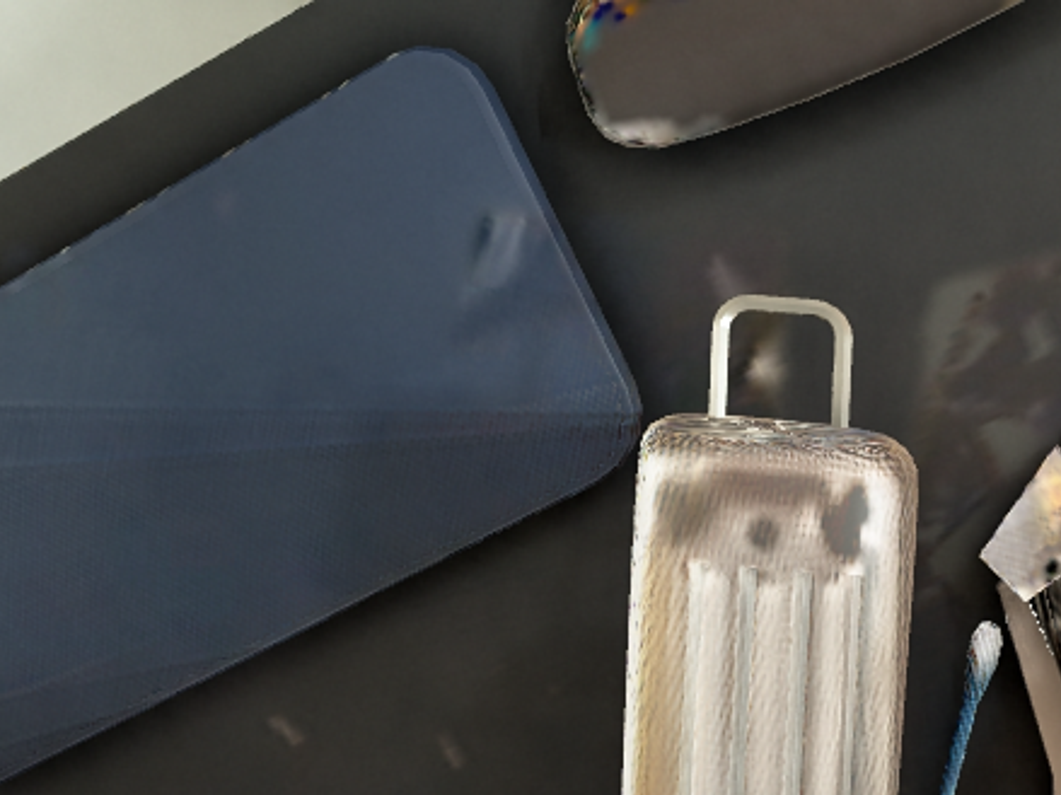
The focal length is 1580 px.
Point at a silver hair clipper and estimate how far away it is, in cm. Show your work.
Pixel: (786, 685)
Edges: (626, 711), (901, 723)
Apparent size = sqrt((901 - 626)^2 + (723 - 711)^2) = 275 px
True size ≈ 3.8 cm
Distance from the camera = focal length * true size / apparent size = 1580 * 3.8 / 275 = 21.8 cm
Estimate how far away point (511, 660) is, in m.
0.290
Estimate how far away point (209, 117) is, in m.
0.271
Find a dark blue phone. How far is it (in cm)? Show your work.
Pixel: (375, 288)
Edges: (94, 232), (297, 634)
Apparent size = sqrt((297 - 94)^2 + (634 - 232)^2) = 450 px
True size ≈ 7.7 cm
Distance from the camera = focal length * true size / apparent size = 1580 * 7.7 / 450 = 27.0 cm
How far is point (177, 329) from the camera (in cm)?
27.2
